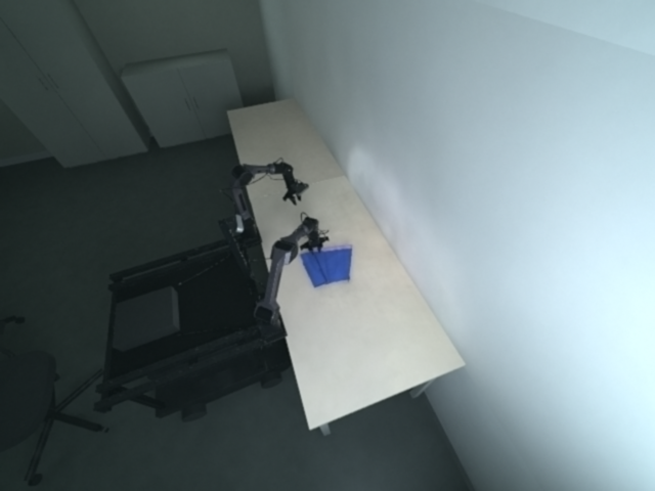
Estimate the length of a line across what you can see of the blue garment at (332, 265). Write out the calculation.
Physical span ≈ 25.2 cm
Edges: (305, 268), (351, 264)
Span in the image = sqrt((351 - 305)^2 + (268 - 264)^2) = 46 px
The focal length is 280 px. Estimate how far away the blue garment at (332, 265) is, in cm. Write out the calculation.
Depth = focal length * physical span / span in the image = 280 * 25.2 / 46 = 153.4 cm
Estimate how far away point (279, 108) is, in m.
2.739
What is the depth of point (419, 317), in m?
1.331
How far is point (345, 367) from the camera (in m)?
1.203
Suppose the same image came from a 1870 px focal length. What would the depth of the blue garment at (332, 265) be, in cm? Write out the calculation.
Depth = focal length * physical span / span in the image = 1870 * 25.2 / 46 = 1024.4 cm
